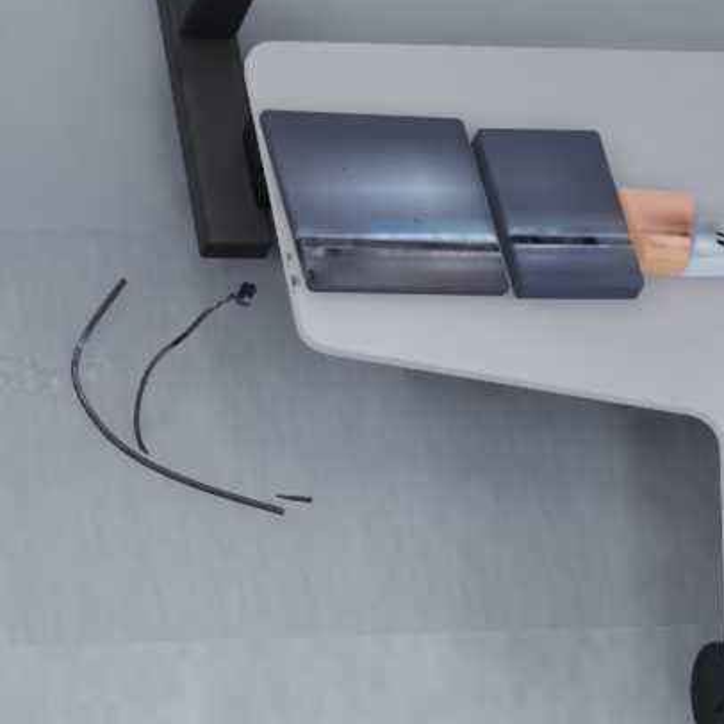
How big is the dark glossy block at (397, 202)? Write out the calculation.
Physical size: about 20.3 cm
Opposite edges: (282, 200), (486, 205)
Apparent size = sqrt((486 - 282)^2 + (205 - 200)^2) = 204 px
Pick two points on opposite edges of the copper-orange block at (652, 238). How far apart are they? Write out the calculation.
Physical size: about 8.2 cm
Opposite edges: (650, 272), (657, 191)
Apparent size = sqrt((657 - 650)^2 + (272 - 191)^2) = 81 px
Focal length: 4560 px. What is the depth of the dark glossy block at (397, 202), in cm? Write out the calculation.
Distance from the camera = focal length * physical size / apparent size = 4560 * 20.3 / 204 = 453.8 cm
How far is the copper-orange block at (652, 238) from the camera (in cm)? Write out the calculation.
Distance from the camera = focal length * physical size / apparent size = 4560 * 8.2 / 81 = 461.6 cm
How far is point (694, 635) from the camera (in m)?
4.40
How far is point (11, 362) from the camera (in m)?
4.29
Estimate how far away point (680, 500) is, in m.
4.48
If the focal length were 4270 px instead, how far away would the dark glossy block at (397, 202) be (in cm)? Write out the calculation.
Distance from the camera = focal length * physical size / apparent size = 4270 * 20.3 / 204 = 424.9 cm
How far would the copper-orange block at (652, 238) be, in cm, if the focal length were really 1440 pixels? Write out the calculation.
Distance from the camera = focal length * physical size / apparent size = 1440 * 8.2 / 81 = 145.8 cm
